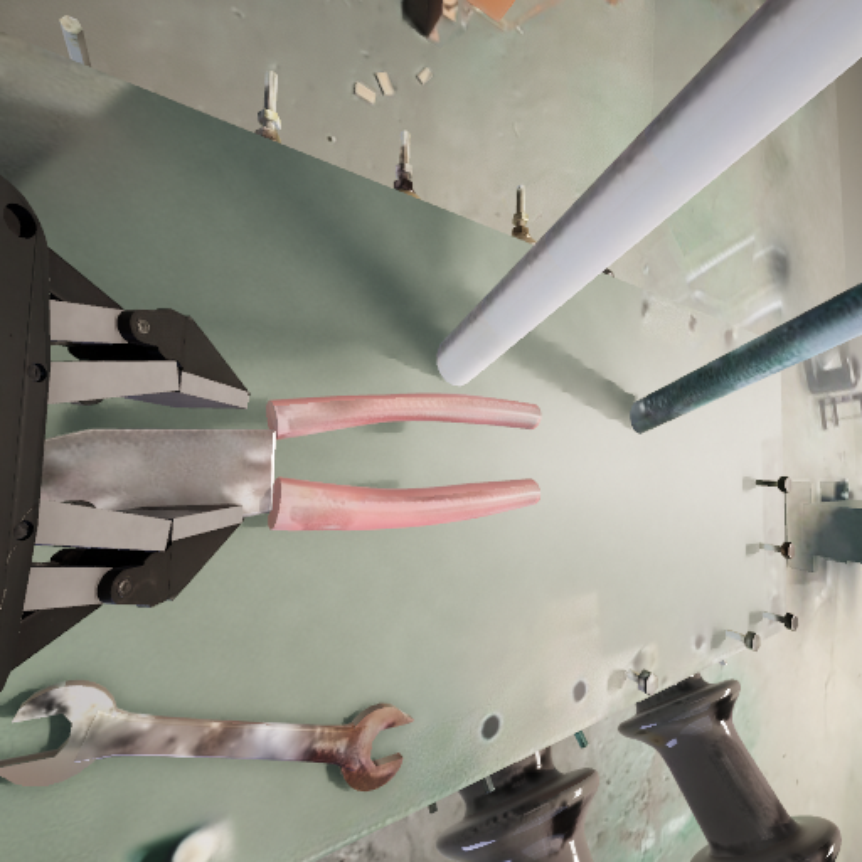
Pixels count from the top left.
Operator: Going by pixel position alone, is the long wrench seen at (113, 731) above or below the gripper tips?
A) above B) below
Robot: B
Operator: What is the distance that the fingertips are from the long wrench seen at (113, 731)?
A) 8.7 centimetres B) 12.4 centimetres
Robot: B
